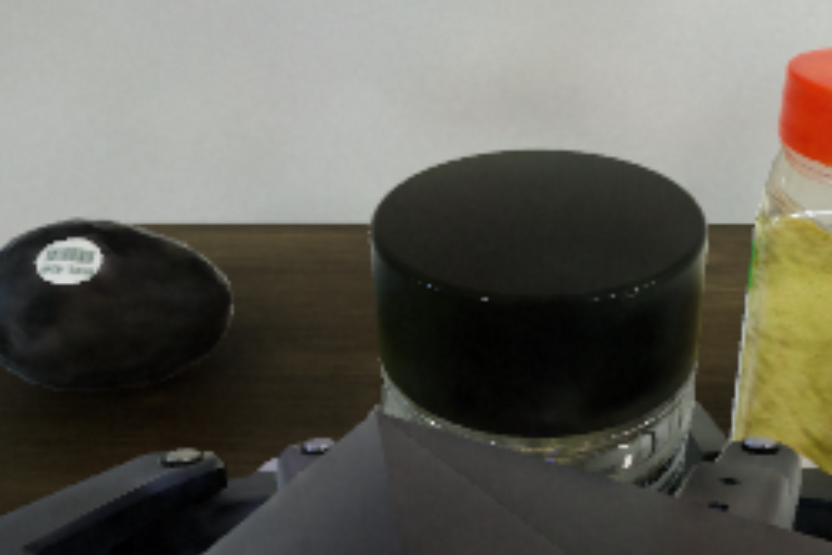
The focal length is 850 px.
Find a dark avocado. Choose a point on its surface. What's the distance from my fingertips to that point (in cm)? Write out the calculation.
Where the fingertips would meet: pixel (538, 449), depth: about 17.5 cm
Dark avocado: pixel (142, 319), depth: about 30.4 cm
Forward = object depth - fingertip depth = 30.4 - 17.5 = 12.9 cm
Right of the fingertips: about -14.1 cm
Down from the fingertips: about -0.3 cm
Distance = sqrt(forward^2 + right^2 + down^2) = sqrt(12.9^2 + (-14.1)^2 + (-0.3)^2) = 19.1 cm
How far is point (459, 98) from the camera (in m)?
0.558
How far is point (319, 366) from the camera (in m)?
0.343
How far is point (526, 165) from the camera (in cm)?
15.4
